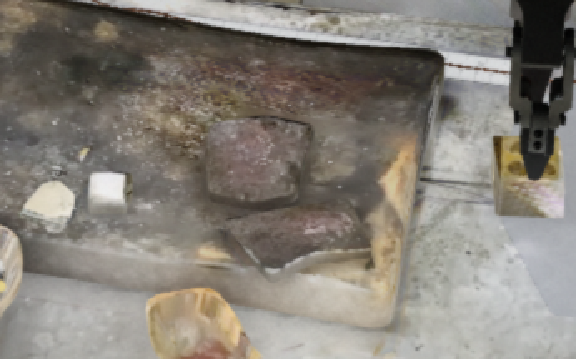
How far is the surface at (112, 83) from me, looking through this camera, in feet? Its depth is about 6.3ft.
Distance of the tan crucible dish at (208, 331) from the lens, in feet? That's 5.9ft.
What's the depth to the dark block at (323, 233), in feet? 6.0ft or so.
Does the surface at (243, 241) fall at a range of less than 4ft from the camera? No.
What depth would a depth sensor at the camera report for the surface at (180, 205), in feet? 6.1ft.
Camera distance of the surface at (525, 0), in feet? The depth is 5.7ft.
